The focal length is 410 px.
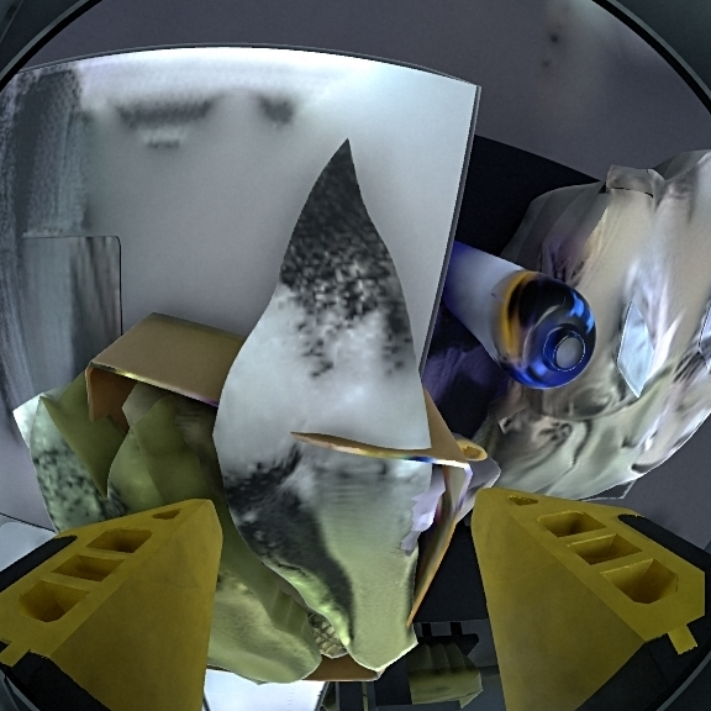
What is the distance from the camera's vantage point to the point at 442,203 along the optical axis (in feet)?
0.42

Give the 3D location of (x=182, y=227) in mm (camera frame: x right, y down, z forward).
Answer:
(-58, -44, 124)

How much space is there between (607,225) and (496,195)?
244 millimetres

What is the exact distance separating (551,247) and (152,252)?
13.79 inches

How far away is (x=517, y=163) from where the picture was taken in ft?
1.59

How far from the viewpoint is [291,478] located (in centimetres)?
10.9

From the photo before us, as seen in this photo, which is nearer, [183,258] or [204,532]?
[204,532]

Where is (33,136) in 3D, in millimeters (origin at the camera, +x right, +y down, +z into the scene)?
(-119, -86, 104)

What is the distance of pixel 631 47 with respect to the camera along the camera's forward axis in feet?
2.19

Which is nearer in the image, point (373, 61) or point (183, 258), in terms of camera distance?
point (373, 61)

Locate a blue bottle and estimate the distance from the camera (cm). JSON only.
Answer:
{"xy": [528, 345], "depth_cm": 22.2}

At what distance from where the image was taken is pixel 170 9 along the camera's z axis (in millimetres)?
606

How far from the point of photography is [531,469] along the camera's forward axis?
390 mm

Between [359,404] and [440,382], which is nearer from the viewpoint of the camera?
[359,404]

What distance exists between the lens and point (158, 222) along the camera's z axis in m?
0.12

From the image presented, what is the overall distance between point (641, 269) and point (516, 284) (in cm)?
16.5

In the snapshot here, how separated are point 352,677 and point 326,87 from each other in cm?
27.5

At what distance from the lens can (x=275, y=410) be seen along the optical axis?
0.341 feet
